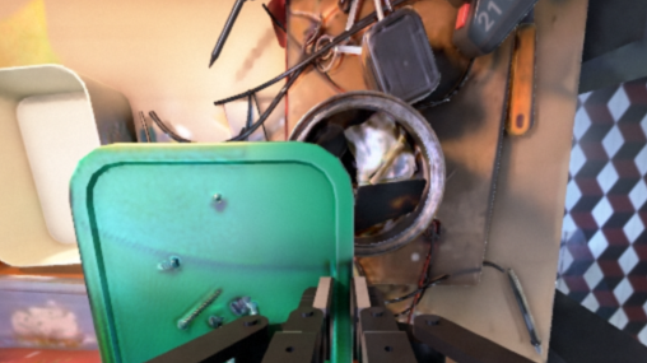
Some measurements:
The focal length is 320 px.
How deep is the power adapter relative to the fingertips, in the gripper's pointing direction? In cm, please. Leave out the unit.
10.8

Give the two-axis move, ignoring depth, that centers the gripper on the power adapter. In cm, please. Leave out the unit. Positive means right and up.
3.7, 14.5

